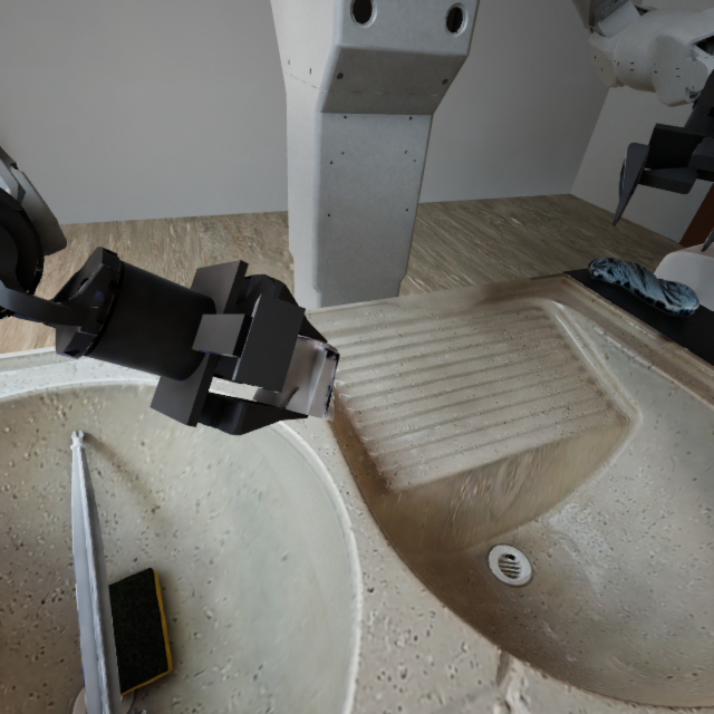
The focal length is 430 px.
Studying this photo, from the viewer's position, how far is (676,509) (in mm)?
558

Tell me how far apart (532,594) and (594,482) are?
19.2cm

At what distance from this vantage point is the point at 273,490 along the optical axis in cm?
48.5

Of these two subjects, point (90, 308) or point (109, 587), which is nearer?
point (90, 308)

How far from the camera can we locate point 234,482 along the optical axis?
518mm

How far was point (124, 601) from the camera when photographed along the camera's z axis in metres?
0.49

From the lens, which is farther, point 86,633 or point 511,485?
point 511,485

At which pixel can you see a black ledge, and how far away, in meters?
(679,330), 0.654 meters

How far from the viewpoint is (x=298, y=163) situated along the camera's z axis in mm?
682

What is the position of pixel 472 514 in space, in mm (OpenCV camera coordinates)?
(153, 209, 573)

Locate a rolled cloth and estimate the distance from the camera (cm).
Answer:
(650,290), 69.5 cm

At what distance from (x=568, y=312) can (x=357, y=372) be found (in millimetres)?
385

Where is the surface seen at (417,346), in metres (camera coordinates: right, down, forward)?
(0.088, -0.015, 0.625)

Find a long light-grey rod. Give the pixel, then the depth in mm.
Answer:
(90, 609), 422 mm

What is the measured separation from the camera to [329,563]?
39.7 cm

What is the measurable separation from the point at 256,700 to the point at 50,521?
0.31 meters

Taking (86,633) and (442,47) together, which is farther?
(442,47)

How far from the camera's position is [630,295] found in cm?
73.4

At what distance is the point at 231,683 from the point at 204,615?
0.270ft

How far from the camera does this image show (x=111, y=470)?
1.733ft
